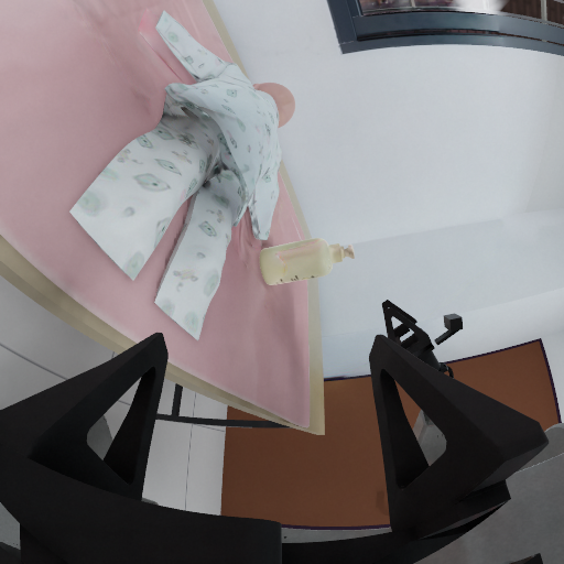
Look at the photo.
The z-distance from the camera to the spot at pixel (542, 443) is 4 cm.
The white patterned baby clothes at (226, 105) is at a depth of 34 cm.
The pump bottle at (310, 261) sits 49 cm from the camera.
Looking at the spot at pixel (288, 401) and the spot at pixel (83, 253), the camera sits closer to the spot at pixel (83, 253).
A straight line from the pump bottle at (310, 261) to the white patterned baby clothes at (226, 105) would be 29 cm long.
